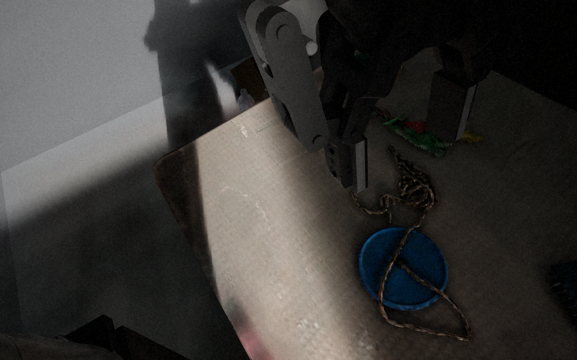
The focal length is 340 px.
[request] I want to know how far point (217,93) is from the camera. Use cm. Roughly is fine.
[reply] about 187 cm
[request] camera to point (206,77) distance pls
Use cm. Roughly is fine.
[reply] about 197 cm
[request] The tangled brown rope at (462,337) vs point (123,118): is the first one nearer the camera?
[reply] yes
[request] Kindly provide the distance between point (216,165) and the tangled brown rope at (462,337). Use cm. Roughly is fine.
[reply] about 41 cm
